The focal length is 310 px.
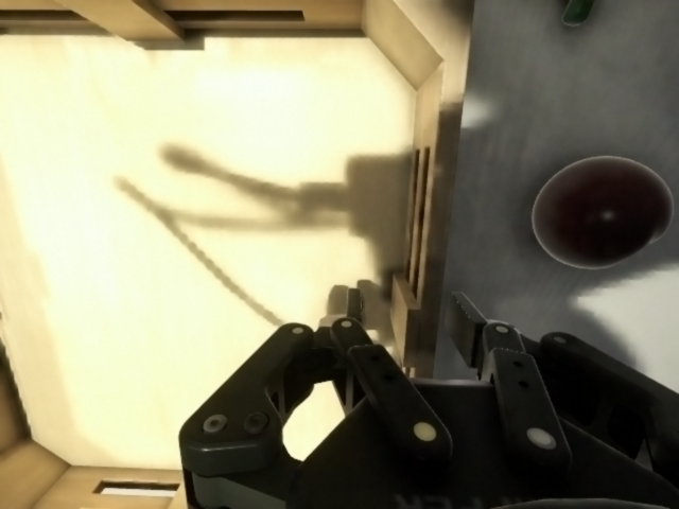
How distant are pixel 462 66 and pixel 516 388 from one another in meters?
0.107

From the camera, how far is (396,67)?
0.507ft

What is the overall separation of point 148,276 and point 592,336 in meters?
0.279

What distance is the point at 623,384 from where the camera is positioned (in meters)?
0.093

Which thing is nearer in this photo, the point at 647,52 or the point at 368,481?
the point at 368,481

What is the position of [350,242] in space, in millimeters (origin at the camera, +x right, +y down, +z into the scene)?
(6, -7, 181)

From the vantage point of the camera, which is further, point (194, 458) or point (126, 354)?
point (126, 354)

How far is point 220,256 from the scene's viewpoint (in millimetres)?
186

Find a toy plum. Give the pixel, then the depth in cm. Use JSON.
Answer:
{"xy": [612, 214], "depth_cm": 13.2}

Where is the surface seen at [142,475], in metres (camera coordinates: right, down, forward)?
(-0.142, 0.160, 0.227)

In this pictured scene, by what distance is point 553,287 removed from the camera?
0.190 meters

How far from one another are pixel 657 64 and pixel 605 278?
0.114 metres

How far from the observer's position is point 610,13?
0.497ft

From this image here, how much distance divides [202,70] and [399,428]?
0.180 m

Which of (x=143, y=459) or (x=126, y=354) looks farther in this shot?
(x=143, y=459)

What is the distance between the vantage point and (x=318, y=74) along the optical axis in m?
0.158

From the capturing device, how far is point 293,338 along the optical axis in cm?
11.2

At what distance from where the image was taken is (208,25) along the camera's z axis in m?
0.151
